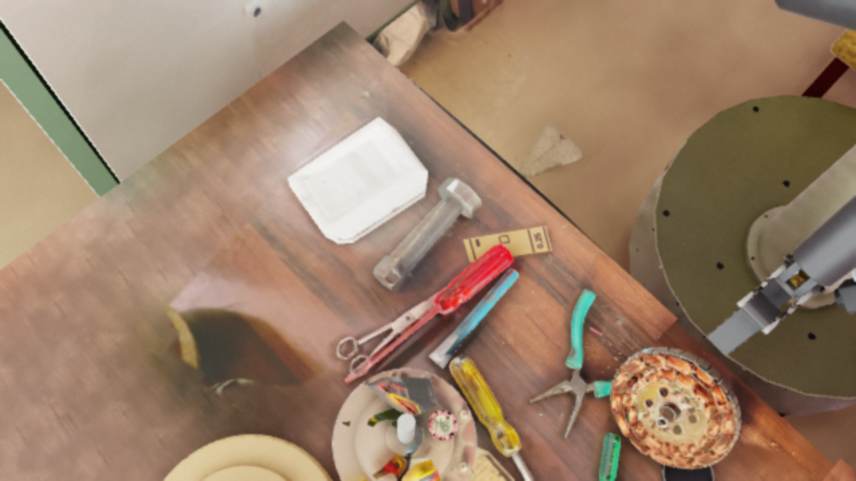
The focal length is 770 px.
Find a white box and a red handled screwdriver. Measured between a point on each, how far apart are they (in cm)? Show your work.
White box: at (363, 190), depth ≈ 90.6 cm
Red handled screwdriver: at (484, 267), depth ≈ 86.4 cm
Gap in the image plane ≈ 16.7 cm
Depth gap = 90.6 − 86.4 = 4.2 cm
Distance = √(gap in the image plane² + depth gap²) = √(16.7² + 4.2²) = 17.2 cm
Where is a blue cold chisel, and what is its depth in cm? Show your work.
Pixel: (448, 350)
Edge pixels: (436, 362), (515, 270)
Size in pixels = √((515 − 436)² + (362 − 270)²) = 121 px
Physical size ≈ 14.1 cm
Distance = focal length × physical size / size in pixels = 770 × 14.1 / 121 = 89.7 cm
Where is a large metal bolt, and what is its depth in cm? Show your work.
Pixel: (389, 269)
Edge pixels: (378, 279), (470, 187)
Size in pixels = √((470 − 378)² + (279 − 187)²) = 130 px
Physical size ≈ 14.9 cm
Distance = focal length × physical size / size in pixels = 770 × 14.9 / 130 = 88.3 cm
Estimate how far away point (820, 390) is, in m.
1.26
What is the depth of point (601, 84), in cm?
190.0
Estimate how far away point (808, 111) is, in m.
1.47
